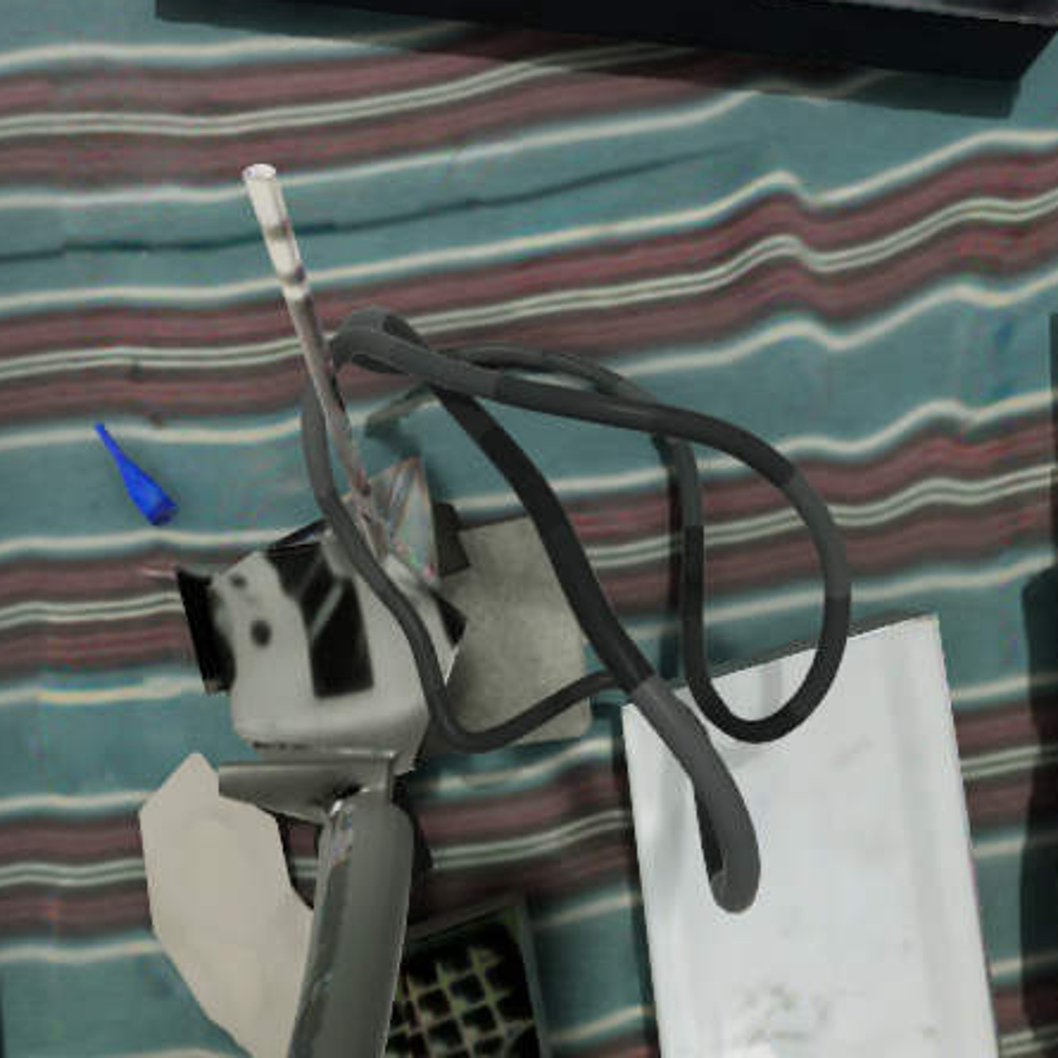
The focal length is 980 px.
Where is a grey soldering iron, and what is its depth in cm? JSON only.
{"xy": [345, 961], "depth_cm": 17.1}
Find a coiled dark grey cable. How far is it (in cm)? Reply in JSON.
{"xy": [723, 811], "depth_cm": 13.3}
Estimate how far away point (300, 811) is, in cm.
21.4
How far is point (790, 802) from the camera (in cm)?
23.2
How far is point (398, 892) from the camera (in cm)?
19.2
